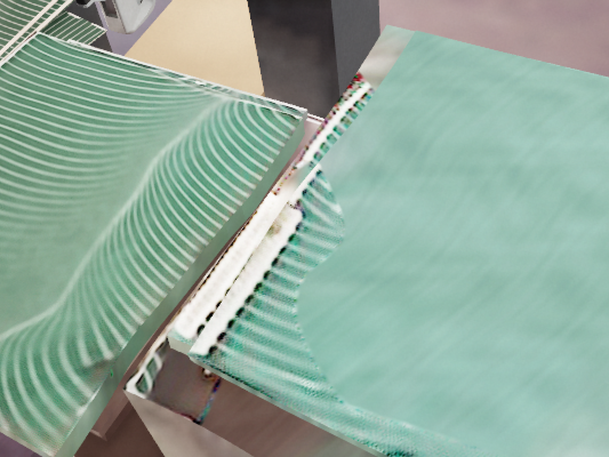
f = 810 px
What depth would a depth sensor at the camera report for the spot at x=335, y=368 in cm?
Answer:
48.5
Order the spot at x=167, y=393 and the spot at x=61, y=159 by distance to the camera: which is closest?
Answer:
spot at x=167, y=393
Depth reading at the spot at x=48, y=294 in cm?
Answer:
64.0
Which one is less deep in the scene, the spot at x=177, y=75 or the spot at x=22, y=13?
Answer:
spot at x=177, y=75
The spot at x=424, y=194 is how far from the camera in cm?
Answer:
56.2
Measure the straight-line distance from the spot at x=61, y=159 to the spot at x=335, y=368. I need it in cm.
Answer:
37.4
